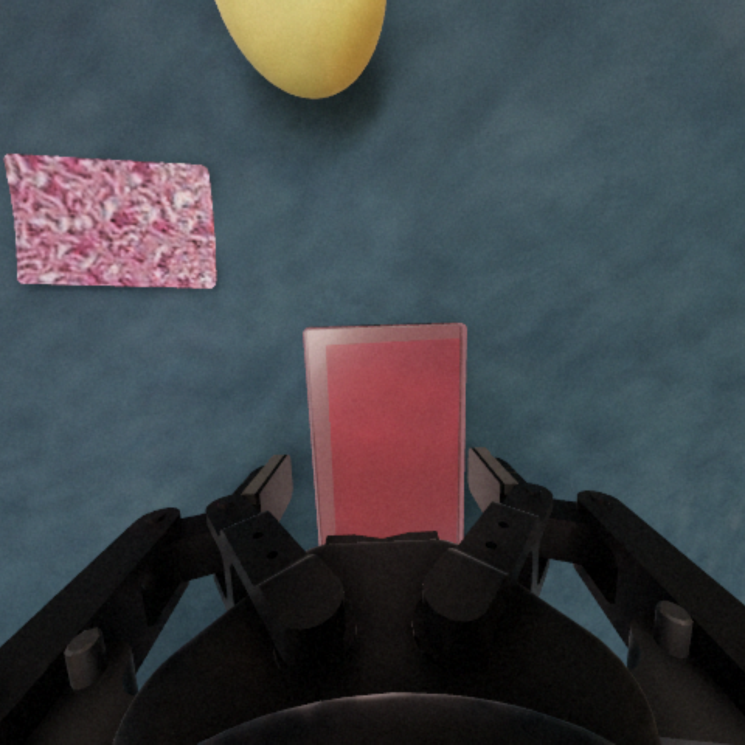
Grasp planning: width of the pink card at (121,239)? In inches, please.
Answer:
2.2
